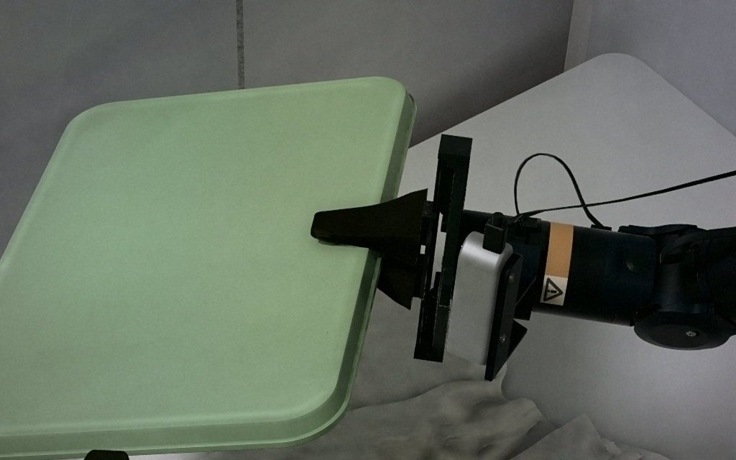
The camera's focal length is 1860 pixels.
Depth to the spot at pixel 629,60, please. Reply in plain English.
The depth at the spot at pixel 629,60 is 1.8 m.
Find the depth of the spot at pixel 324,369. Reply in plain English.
The z-distance from the camera to the spot at pixel 324,369 is 1.1 m.
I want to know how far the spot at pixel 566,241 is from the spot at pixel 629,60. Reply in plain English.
The 3D distance between the spot at pixel 566,241 and the spot at pixel 629,60 comes to 0.7 m.
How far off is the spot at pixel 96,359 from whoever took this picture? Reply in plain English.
Looking through the camera, the spot at pixel 96,359 is about 1.1 m away.
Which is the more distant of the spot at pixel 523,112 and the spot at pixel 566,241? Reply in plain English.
Of the spot at pixel 523,112 and the spot at pixel 566,241, the more distant from the viewpoint is the spot at pixel 523,112.
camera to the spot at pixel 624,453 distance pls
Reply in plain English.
The spot at pixel 624,453 lies at roughly 1.4 m from the camera.
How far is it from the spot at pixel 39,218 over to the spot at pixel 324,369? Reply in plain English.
The spot at pixel 39,218 and the spot at pixel 324,369 are 0.3 m apart.
